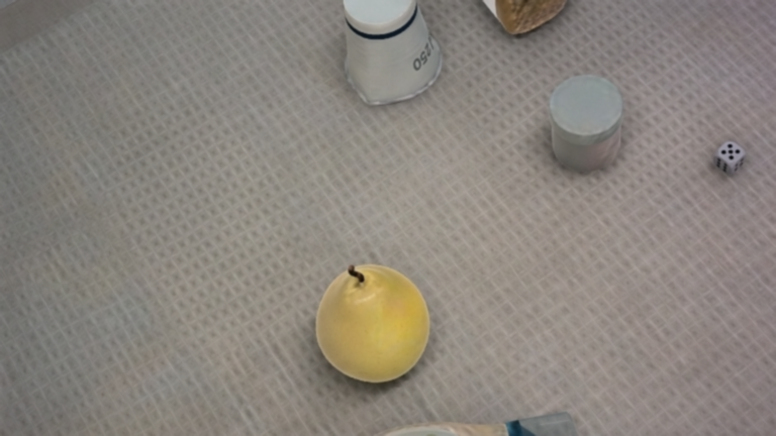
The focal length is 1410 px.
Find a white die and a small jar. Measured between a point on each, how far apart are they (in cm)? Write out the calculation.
White die: pixel (735, 154), depth ≈ 99.0 cm
Small jar: pixel (564, 149), depth ≈ 100.0 cm
Difference in the image plane ≈ 11.9 cm
Depth difference = 100.0 - 99.0 = 1.0 cm
Straight-line distance = √(difference in the image plane² + depth difference²) = √(11.9² + 1.0²) = 11.9 cm
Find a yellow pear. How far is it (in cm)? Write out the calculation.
Position in the image: (377, 343)
Edge pixels: (355, 378), (391, 268)
Apparent span = √((391 - 355)² + (378 - 268)²) = 116 px
Real span ≈ 7.6 cm
Depth = focal length · real span / apparent span = 1410 · 7.6 / 116 = 92.4 cm
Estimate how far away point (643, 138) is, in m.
1.024
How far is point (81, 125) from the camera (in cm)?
109.2
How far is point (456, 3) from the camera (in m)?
1.106
